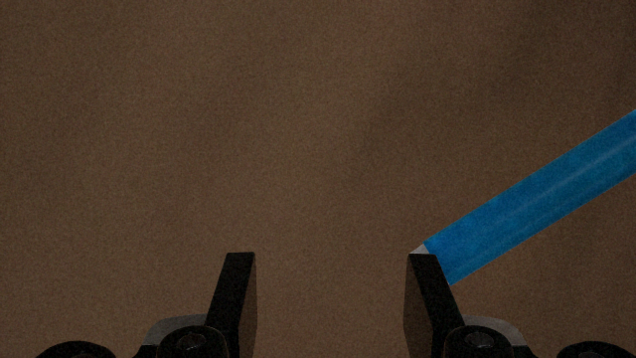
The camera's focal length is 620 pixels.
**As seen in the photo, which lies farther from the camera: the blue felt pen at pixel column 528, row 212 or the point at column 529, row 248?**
point at column 529, row 248

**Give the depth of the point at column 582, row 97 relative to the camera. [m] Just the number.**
0.347

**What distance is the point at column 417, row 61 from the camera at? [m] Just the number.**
0.345

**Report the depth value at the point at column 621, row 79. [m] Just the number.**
0.346

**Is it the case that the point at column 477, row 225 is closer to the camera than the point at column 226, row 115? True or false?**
True

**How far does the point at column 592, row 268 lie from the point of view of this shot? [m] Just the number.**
0.351

